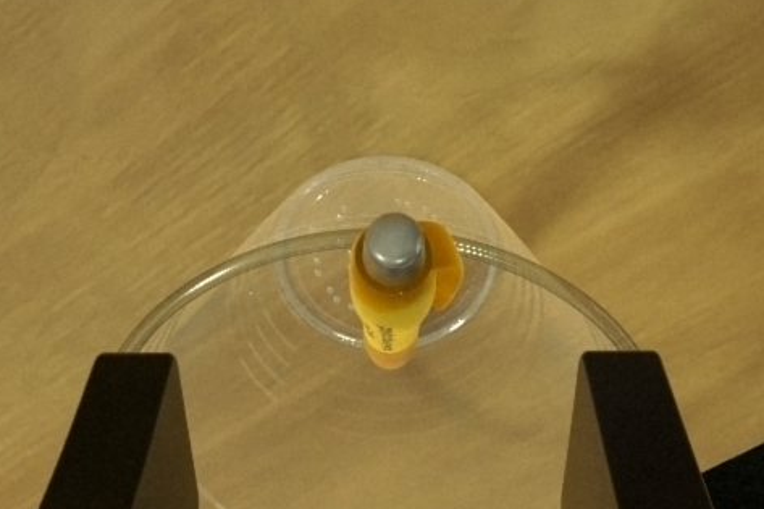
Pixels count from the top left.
Operator: Report fingertip-to-surface at (322, 20) range. (Unit: m) Reply in plain English.
Robot: Looks like 0.12 metres.
Operator: Work out how far left or right the surface at (679, 83) is from the claw. (Unit: m) Reply in plain English.
Robot: Estimate: 0.06 metres right.
Operator: how far ahead of the gripper tips is the yellow pen at (393, 309) along its axis
(Unit: m) Reply in plain English.
Robot: Around 0.02 metres forward.
